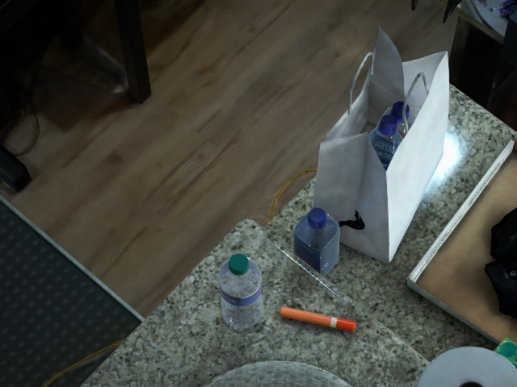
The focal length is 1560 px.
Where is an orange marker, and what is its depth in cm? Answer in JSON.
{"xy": [298, 314], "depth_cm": 242.8}
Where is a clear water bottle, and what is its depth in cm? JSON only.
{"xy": [244, 314], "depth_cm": 238.2}
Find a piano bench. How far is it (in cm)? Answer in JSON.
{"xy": [137, 78], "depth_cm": 361.9}
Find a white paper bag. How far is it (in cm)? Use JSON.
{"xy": [401, 194], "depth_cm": 245.3}
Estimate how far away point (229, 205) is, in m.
3.61
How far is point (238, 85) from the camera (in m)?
3.74
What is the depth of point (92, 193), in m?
3.63
